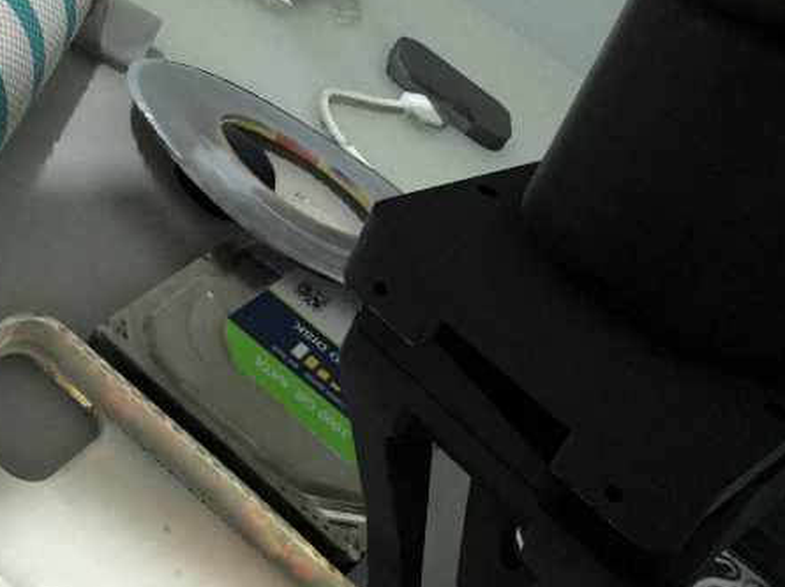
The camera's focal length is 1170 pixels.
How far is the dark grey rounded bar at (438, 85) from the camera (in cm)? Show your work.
Physical size ≈ 8.3 cm
Endpoints: (389, 50), (509, 137)
Size in the image = √((509 - 389)² + (137 - 50)²) = 148 px
Distance = focal length · physical size / size in the image = 1170 · 8.3 / 148 = 65.6 cm
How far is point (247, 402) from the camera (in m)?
0.35
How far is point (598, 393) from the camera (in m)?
0.16
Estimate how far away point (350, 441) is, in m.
0.36
